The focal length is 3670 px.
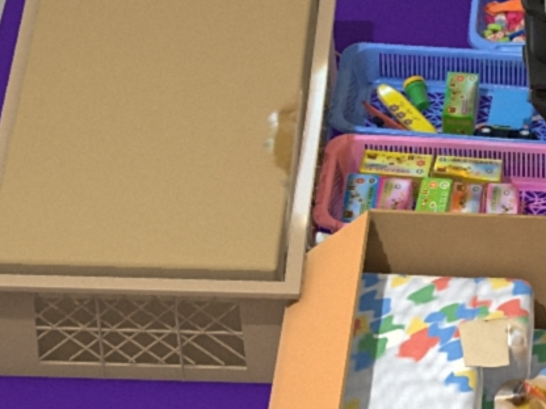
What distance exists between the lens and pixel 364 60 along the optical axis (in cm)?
366.7

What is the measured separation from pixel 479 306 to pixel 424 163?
0.961ft

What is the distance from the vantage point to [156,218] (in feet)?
11.019

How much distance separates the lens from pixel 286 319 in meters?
3.294

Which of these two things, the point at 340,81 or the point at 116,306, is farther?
the point at 340,81

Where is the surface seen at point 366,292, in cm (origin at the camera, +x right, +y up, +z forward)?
(8.5, -8.0, 330.5)

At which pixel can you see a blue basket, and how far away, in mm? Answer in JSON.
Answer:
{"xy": [366, 76], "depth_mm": 3681}

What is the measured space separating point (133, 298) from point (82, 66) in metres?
0.281

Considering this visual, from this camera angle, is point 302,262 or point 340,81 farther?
point 340,81

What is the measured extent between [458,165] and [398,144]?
2.53 inches

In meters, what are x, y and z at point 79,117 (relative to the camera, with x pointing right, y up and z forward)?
(-0.182, 0.082, 3.464)

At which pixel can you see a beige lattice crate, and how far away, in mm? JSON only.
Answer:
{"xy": [261, 306], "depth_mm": 3321}

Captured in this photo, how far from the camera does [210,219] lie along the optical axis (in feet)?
11.003

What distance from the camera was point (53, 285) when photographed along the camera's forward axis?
331.3cm

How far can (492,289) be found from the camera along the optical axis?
330.1 cm

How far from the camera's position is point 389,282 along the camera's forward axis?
331.4cm

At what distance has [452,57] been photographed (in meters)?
3.654

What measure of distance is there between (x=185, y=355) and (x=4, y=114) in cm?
29.8
